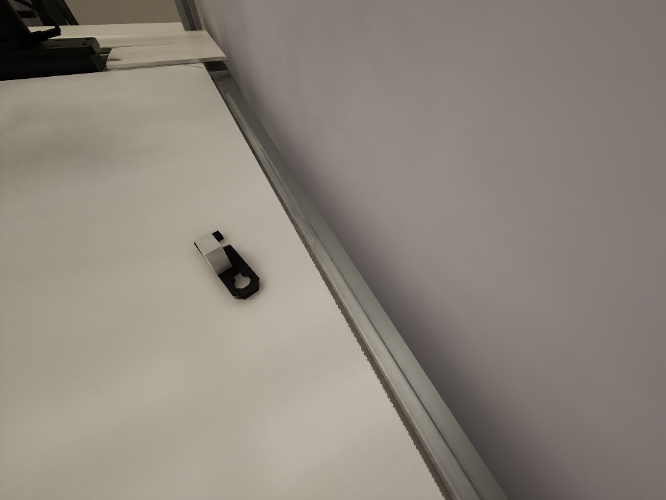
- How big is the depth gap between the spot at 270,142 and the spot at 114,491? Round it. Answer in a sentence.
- The distance from the camera to the spot at 270,142 exceeds that to the spot at 114,491 by 20 cm.
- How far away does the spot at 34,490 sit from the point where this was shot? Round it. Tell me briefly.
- The depth of the spot at 34,490 is 8 cm.
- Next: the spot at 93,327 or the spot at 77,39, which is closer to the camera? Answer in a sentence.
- The nearer to the camera, of the spot at 93,327 and the spot at 77,39, is the spot at 93,327.
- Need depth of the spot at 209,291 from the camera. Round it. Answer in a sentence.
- The camera is separated from the spot at 209,291 by 13 cm.
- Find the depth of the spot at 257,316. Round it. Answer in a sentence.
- Seen from the camera, the spot at 257,316 lies at a depth of 12 cm.
